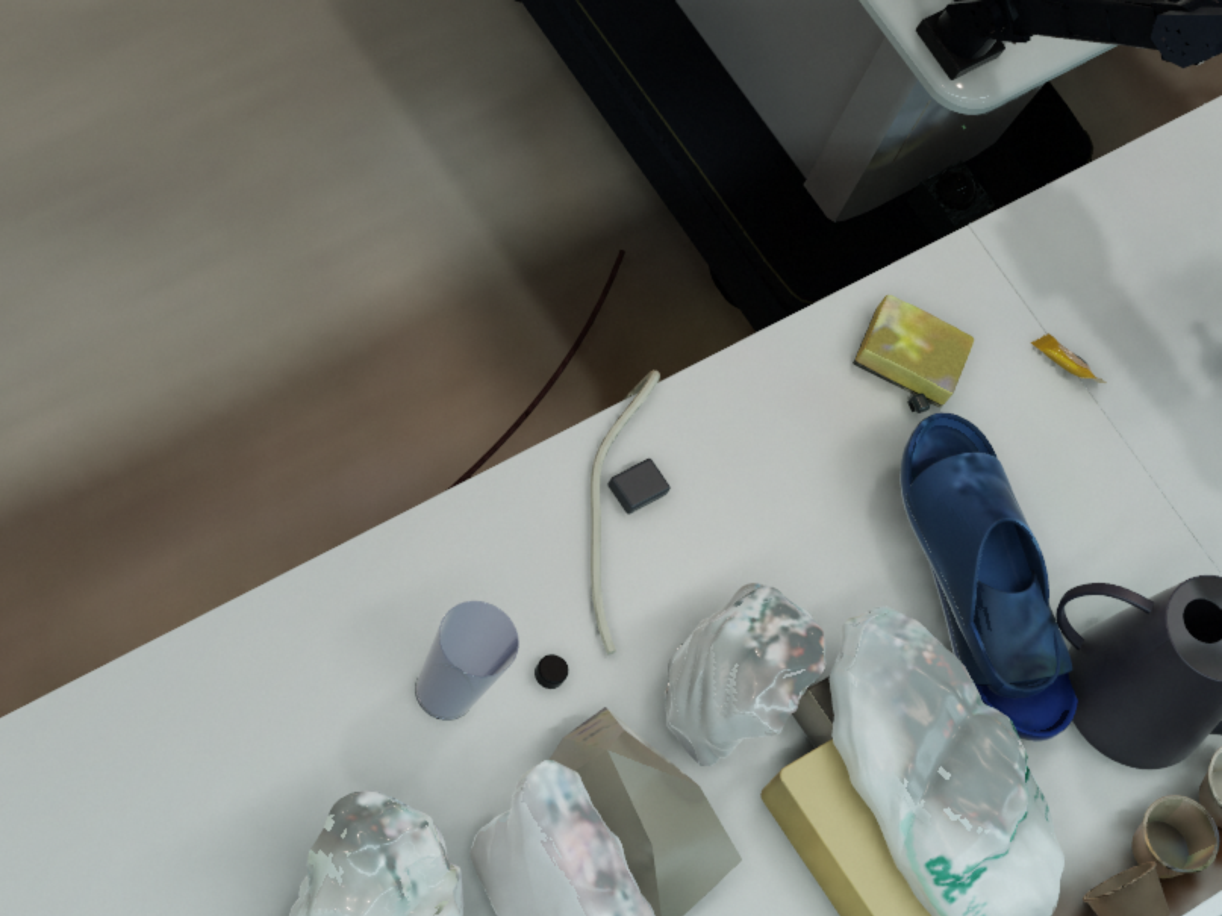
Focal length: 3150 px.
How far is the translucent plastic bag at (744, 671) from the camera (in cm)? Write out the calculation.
Real size ≈ 16.7 cm
Edges: (681, 744), (802, 607)
Size in the image = √((802 − 681)² + (744 − 607)²) = 183 px
Distance from the camera = focal length × real size ÷ size in the image = 3150 × 16.7 ÷ 183 = 287.5 cm
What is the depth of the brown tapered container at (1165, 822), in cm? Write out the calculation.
Real size ≈ 7.6 cm
Edges: (1142, 820), (1214, 859)
Size in the image = √((1214 − 1142)² + (859 − 820)²) = 82 px
Distance from the camera = focal length × real size ÷ size in the image = 3150 × 7.6 ÷ 82 = 292.0 cm
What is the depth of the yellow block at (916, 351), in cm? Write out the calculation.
Real size ≈ 10.1 cm
Edges: (868, 327), (961, 374)
Size in the image = √((961 − 868)² + (374 − 327)²) = 104 px
Distance from the camera = focal length × real size ÷ size in the image = 3150 × 10.1 ÷ 104 = 305.9 cm
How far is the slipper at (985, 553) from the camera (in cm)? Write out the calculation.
Real size ≈ 9.9 cm
Edges: (936, 576), (1032, 532)
Size in the image = √((1032 − 936)² + (576 − 532)²) = 106 px
Distance from the camera = focal length × real size ÷ size in the image = 3150 × 9.9 ÷ 106 = 294.2 cm
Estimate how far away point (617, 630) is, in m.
2.91
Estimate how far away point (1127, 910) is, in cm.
285.6
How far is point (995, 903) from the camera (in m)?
2.77
